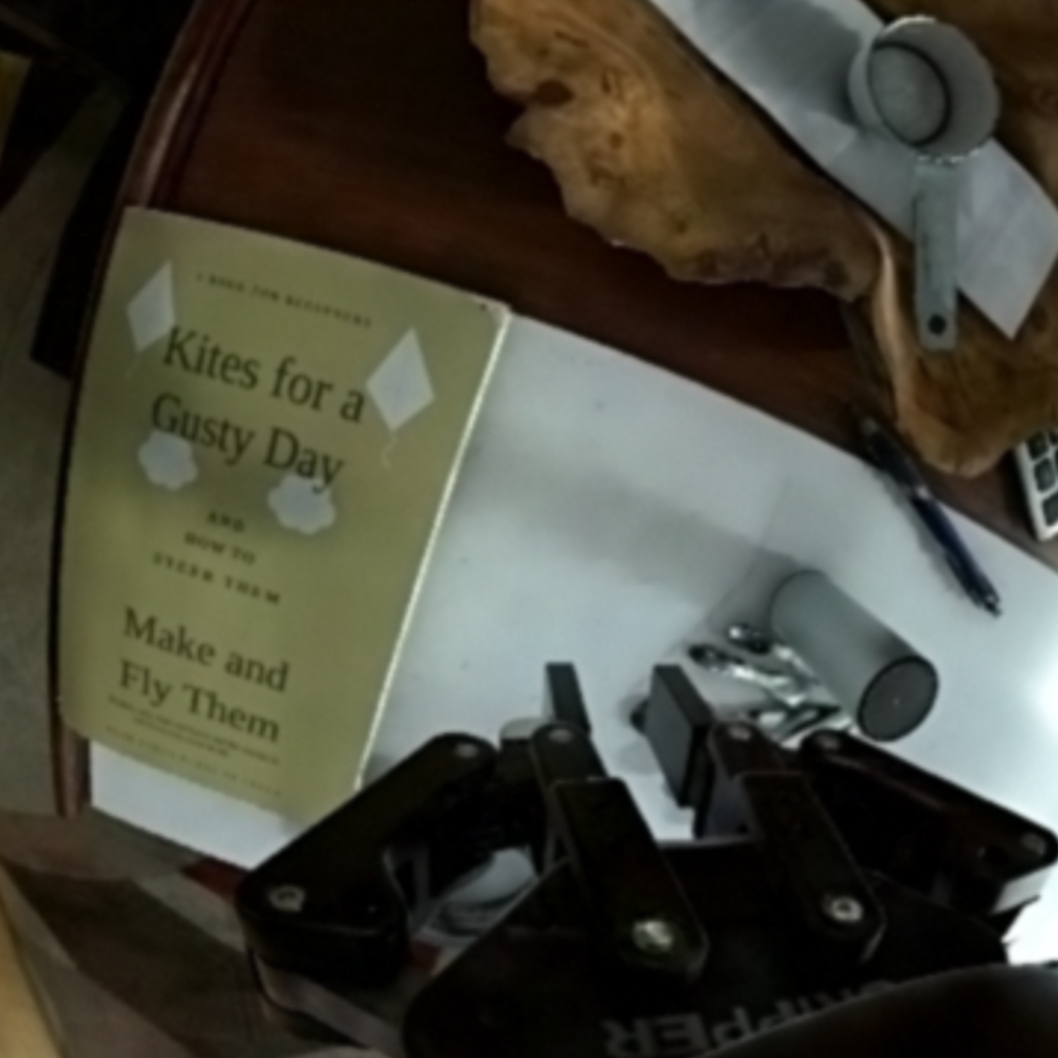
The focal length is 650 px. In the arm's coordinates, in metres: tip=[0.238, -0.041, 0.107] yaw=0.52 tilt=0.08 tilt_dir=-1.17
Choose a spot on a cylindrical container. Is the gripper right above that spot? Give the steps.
Cylindrical container: pixel (846, 648)
Going straight down, the gripper lands at: (574, 581)
Error right in the picture ≈ 0.086 m
Error up in the picture ≈ 0.003 m
Picture right, in the arm's axes = (cos(yaw), sin(yaw)) = (cos(0.52), sin(0.52)) = (0.868, 0.497)
Picture up, in the arm's axes = (-sin(yaw), cos(yaw)) = (-0.497, 0.868)
Move = error right × picture right + error up × picture up = 0.086 × (0.868, 0.497) + 0.003 × (-0.497, 0.868) = (0.073, 0.045) m
Goal = tip + move = (0.238, -0.041) + (0.073, 0.045) = (0.311, 0.004) m
Length of the move = √(0.073² + 0.045²) = 0.086 m
Lined up (within 0.02 m)? 0.086 ≥ 0.02, so no
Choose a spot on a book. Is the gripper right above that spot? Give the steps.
Book: pixel (246, 489)
Going straight down, the gripper lands at: (574, 581)
Error right in the picture ≈ -0.114 m
Error up in the picture ≈ 0.041 m
Picture right, in the arm's axes = (cos(yaw), sin(yaw)) = (cos(0.52), sin(0.52)) = (0.868, 0.497)
Picture up, in the arm's axes = (-sin(yaw), cos(yaw)) = (-0.497, 0.868)
Move = error right × picture right + error up × picture up = -0.114 × (0.868, 0.497) + 0.041 × (-0.497, 0.868) = (-0.119, -0.021) m
Goal = tip + move = (0.238, -0.041) + (-0.119, -0.021) = (0.119, -0.062) m
Length of the move = √((-0.119)² + (-0.021)²) = 0.121 m
Lined up (within 0.02 m)? 0.121 ≥ 0.02, so no
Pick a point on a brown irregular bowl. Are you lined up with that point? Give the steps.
Brown irregular bowl: pixel (583, 60)
Going straight down, the gripper lands at: (574, 581)
Error right in the picture ≈ -0.012 m
Error up in the picture ≈ 0.178 m
Picture right, in the arm's axes = (cos(yaw), sin(yaw)) = (cos(0.52), sin(0.52)) = (0.868, 0.497)
Picture up, in the arm's axes = (-sin(yaw), cos(yaw)) = (-0.497, 0.868)
Move = error right × picture right + error up × picture up = -0.012 × (0.868, 0.497) + 0.178 × (-0.497, 0.868) = (-0.099, 0.149) m
Goal = tip + move = (0.238, -0.041) + (-0.099, 0.149) = (0.139, 0.108) m
Length of the move = √((-0.099)² + 0.149²) = 0.179 m
Lined up (within 0.02 m)? 0.179 ≥ 0.02, so no
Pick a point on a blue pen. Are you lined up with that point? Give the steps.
Blue pen: pixel (953, 548)
Going straight down, the gripper lands at: (574, 581)
Error right in the picture ≈ 0.165 m
Error up in the picture ≈ 0.025 m
Picture right, in the arm's axes = (cos(yaw), sin(yaw)) = (cos(0.52), sin(0.52)) = (0.868, 0.497)
Picture up, in the arm's axes = (-sin(yaw), cos(yaw)) = (-0.497, 0.868)
Move = error right × picture right + error up × picture up = 0.165 × (0.868, 0.497) + 0.025 × (-0.497, 0.868) = (0.131, 0.104) m
Goal = tip + move = (0.238, -0.041) + (0.131, 0.104) = (0.369, 0.063) m
Length of the move = √(0.131² + 0.104²) = 0.167 m
Lined up (within 0.02 m)? 0.167 ≥ 0.02, so no
